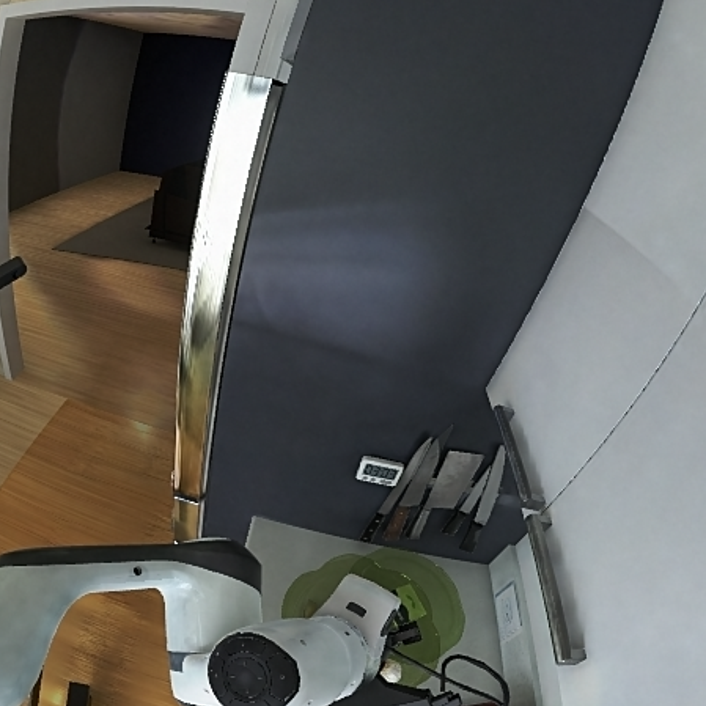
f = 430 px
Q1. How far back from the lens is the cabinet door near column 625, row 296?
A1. It's 411 mm away.

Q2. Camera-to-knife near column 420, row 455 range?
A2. Looks like 789 mm.

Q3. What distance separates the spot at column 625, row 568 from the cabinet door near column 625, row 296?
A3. Approximately 285 mm.

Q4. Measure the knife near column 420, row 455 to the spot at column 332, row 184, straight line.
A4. Straight line: 508 mm.

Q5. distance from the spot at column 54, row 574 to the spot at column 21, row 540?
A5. About 1788 mm.

